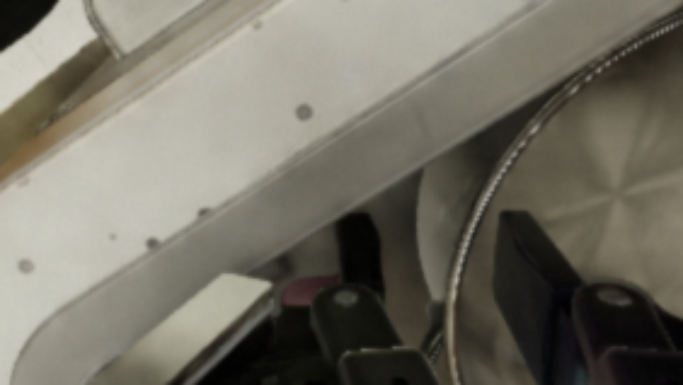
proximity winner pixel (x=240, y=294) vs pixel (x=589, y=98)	Pixel (x=240, y=294)
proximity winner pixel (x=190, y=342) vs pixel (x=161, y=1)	Pixel (x=190, y=342)
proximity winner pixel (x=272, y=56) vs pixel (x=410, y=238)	Pixel (x=272, y=56)
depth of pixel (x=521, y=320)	15 centimetres
